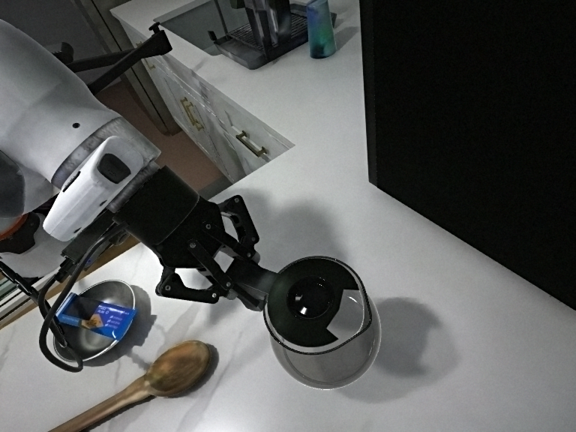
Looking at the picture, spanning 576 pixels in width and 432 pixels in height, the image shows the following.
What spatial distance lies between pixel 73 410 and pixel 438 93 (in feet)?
2.028

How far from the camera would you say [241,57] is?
1.057m

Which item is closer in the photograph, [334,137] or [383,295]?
[383,295]

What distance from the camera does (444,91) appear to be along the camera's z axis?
1.140 feet

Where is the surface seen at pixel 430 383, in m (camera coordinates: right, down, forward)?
(0.165, 0.195, 0.385)

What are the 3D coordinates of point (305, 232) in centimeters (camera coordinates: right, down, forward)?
(3.0, 2.9, 56.7)

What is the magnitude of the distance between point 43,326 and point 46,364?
0.991ft

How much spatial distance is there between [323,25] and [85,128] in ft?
2.695

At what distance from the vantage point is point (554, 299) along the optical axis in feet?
1.354

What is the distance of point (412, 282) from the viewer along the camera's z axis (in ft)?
1.535

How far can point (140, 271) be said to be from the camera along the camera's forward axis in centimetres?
59.3

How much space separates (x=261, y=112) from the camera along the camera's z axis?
33.39 inches

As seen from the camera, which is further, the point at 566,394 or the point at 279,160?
the point at 279,160

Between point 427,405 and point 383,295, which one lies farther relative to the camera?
point 383,295

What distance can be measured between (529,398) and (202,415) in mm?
376

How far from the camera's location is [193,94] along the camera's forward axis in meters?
1.421

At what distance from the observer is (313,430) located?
380mm
